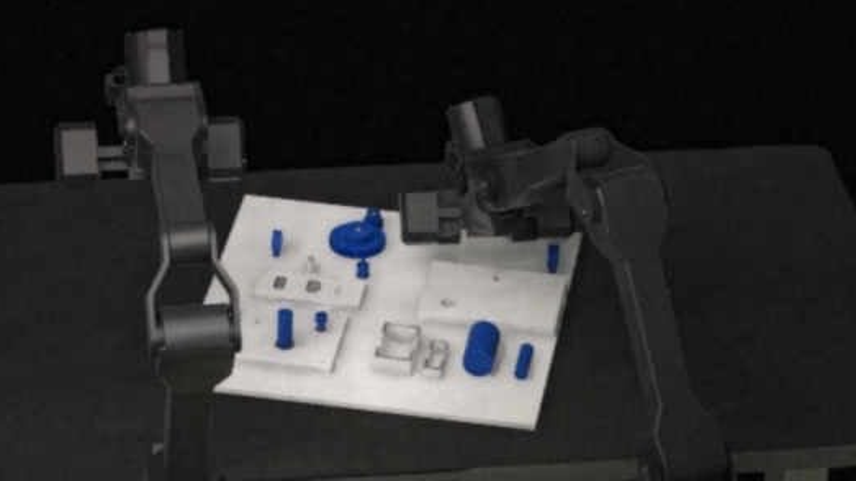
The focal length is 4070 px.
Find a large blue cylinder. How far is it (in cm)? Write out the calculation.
Location: (482, 360)
Endpoints: (474, 376), (488, 322)
Size in the image = √((488 − 474)² + (376 − 322)²) = 56 px
Real size ≈ 6.2 cm
Depth = focal length × real size ÷ size in the image = 4070 × 6.2 ÷ 56 = 450.6 cm
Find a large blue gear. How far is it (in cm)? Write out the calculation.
Location: (351, 241)
Endpoints: (329, 240), (385, 240)
Size in the image = 385 − 329 = 56 px
Real size ≈ 6.2 cm
Depth = focal length × real size ÷ size in the image = 4070 × 6.2 ÷ 56 = 450.6 cm
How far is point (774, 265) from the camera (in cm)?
450.8
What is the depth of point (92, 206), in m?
4.571
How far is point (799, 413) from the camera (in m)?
4.264
